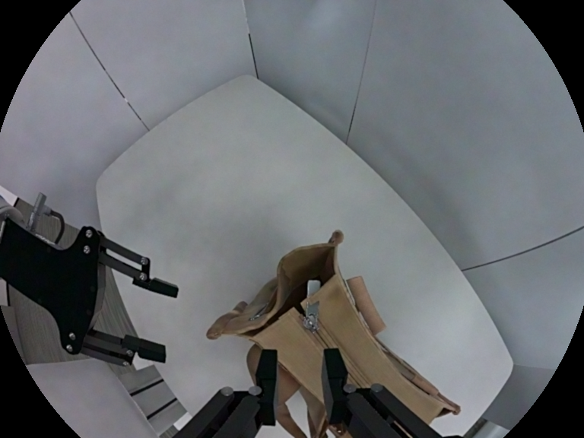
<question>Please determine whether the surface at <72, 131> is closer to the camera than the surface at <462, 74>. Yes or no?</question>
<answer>No.</answer>
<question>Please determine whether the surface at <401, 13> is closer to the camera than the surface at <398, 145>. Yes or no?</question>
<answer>Yes.</answer>
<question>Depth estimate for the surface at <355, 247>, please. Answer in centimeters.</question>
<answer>Around 35.1cm.</answer>
